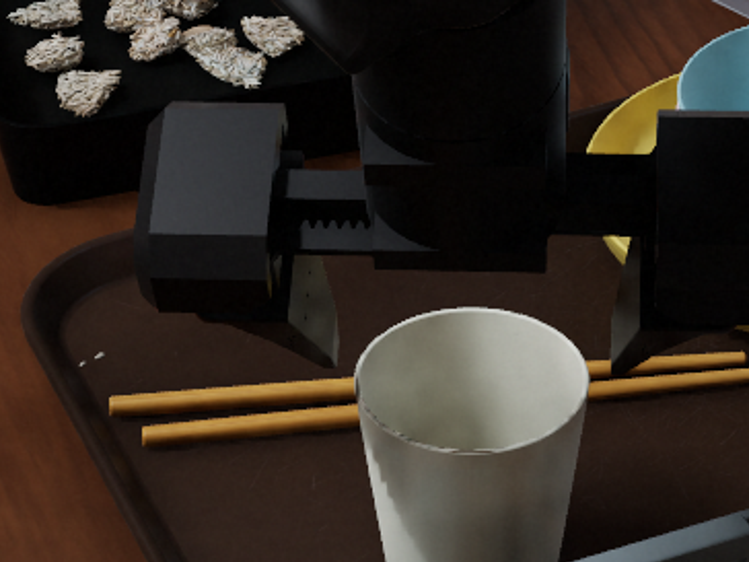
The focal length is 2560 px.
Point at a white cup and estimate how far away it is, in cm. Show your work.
Pixel: (431, 398)
Endpoints: (368, 470), (582, 430)
Apparent span = √((582 - 368)² + (470 - 430)²) = 218 px
True span ≈ 7.0 cm
Distance from the camera = focal length × true span / apparent span = 2560 × 7.0 / 218 = 82.2 cm
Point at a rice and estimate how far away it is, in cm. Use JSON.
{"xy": [190, 42], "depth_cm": 113.6}
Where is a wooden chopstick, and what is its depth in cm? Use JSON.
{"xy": [264, 398], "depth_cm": 94.3}
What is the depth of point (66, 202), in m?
1.063
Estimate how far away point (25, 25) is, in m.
1.171
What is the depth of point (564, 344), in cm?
83.6
